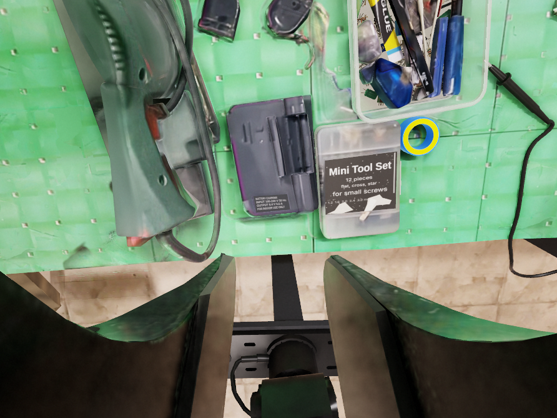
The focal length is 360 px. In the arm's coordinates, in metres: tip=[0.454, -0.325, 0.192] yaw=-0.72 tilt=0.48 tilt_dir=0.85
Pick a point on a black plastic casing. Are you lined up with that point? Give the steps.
Black plastic casing: at (285, 8)
Spot straight below the gripper: (268, 146)
Error right in the image ≈ 0.016 m
Error up in the image ≈ 0.133 m
Image right, in the arm's axes = (cos(yaw), sin(yaw)) = (cos(-0.72), sin(-0.72)) = (0.752, -0.659)
Image up, in the arm's axes = (-sin(yaw), cos(yaw)) = (0.659, 0.752)
Move = error right × image right + error up × image up = 0.016 × (0.752, -0.659) + 0.133 × (0.659, 0.752) = (0.100, 0.089) m
New position = tip + move = (0.454, -0.325) + (0.100, 0.089) = (0.554, -0.236) m
Length of the move = √(0.100² + 0.089²) = 0.134 m
Lined up (within 0.02 m)? 0.134 ≥ 0.02, so no
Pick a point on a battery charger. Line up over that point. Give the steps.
Battery charger: at (290, 187)
Spot straight below the gripper: (268, 146)
Error right in the image ≈ 0.023 m
Error up in the image ≈ -0.045 m
Image right, in the arm's axes = (cos(yaw), sin(yaw)) = (cos(-0.72), sin(-0.72)) = (0.752, -0.659)
Image up, in the arm's axes = (-sin(yaw), cos(yaw)) = (0.659, 0.752)
Move = error right × image right + error up × image up = 0.023 × (0.752, -0.659) + (-0.045) × (0.659, 0.752) = (-0.012, -0.049) m
New position = tip + move = (0.454, -0.325) + (-0.012, -0.049) = (0.442, -0.374) m
Length of the move = √((-0.012)² + (-0.049)²) = 0.050 m
Already lined up (within 0.02 m)? 0.050 ≥ 0.02, so no
